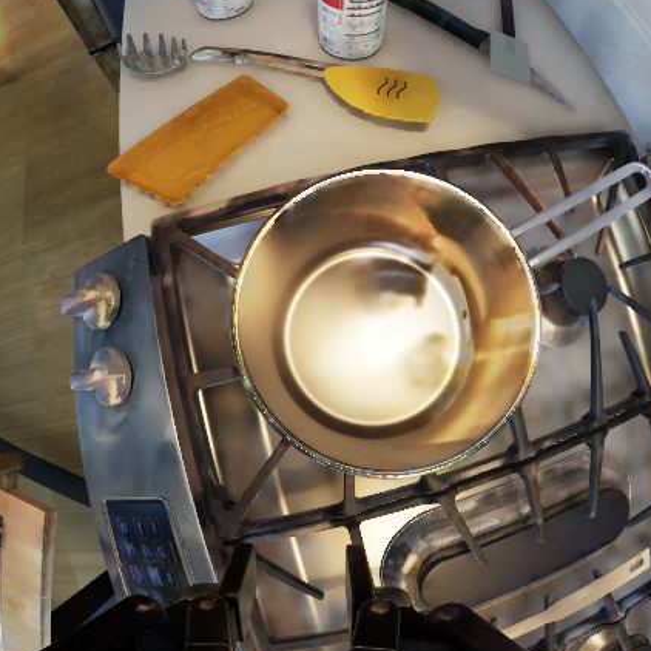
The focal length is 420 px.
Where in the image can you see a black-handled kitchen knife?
(454, 23)

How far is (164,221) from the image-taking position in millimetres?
334

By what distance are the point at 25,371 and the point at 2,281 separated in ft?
1.270

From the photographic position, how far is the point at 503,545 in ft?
1.075

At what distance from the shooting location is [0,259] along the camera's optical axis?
4.318ft

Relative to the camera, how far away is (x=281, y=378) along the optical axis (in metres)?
0.299

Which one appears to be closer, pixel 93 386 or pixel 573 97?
pixel 93 386

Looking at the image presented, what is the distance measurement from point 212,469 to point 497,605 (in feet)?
1.077

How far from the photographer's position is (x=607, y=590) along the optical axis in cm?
27.7

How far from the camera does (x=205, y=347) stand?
14.10 inches

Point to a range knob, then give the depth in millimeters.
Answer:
[108, 296], 328 millimeters

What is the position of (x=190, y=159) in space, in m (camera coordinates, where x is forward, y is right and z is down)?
(0.387, -0.137, -0.167)

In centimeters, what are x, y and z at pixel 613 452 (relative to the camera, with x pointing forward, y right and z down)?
(37.3, 31.6, 14.4)

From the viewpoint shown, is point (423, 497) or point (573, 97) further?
point (573, 97)

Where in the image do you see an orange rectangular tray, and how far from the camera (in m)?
[185,151], 0.388 m

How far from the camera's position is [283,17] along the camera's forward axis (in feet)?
1.390

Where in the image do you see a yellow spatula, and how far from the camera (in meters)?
[412,97], 0.372 meters

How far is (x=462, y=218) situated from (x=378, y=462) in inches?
5.99

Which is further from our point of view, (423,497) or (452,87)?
(452,87)

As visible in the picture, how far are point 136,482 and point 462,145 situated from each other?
0.453 m

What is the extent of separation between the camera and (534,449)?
0.305 metres

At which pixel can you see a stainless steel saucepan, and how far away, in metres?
[374, 341], 0.311 metres
